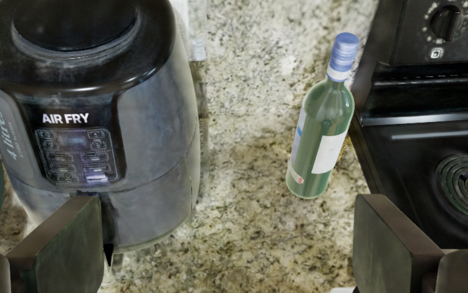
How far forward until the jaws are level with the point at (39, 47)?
39.3cm forward.
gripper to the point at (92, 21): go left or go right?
Left!
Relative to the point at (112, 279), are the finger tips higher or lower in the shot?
In the shot, the finger tips appear higher than the point at (112, 279).
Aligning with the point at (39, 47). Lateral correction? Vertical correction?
20.9cm to the left and 5.8cm up.
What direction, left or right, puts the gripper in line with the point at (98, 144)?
The answer is left.
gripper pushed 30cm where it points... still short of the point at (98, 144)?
yes
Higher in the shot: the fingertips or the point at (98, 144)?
In the shot, the point at (98, 144) appears higher than the fingertips.
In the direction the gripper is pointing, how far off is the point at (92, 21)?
I'd say 41.2cm.
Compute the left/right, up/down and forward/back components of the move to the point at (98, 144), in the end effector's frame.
Move 15.2cm to the left, 4.9cm down and 39.5cm forward.
